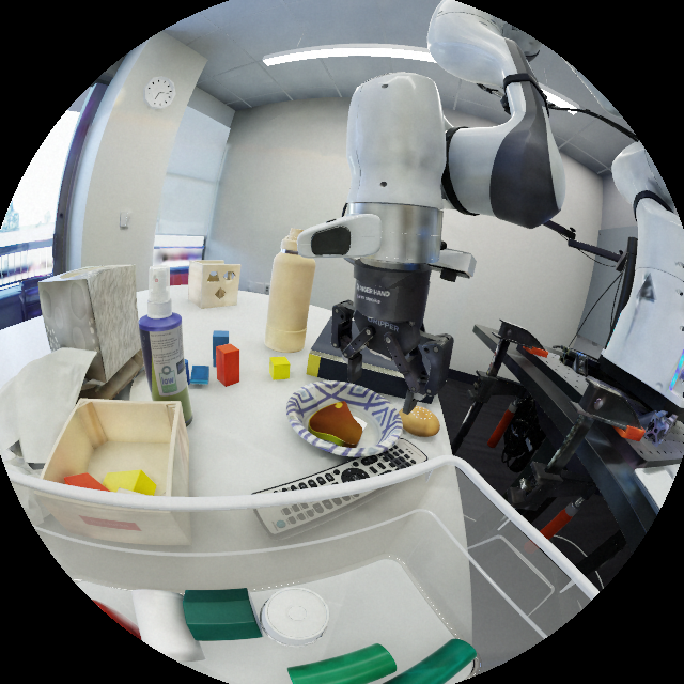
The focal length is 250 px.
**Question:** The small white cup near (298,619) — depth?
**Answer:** 74 mm.

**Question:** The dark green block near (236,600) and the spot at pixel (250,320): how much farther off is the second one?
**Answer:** 599 mm.

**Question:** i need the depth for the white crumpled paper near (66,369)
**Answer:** 146 mm.

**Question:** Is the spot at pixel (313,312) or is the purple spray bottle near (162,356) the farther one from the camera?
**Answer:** The spot at pixel (313,312).

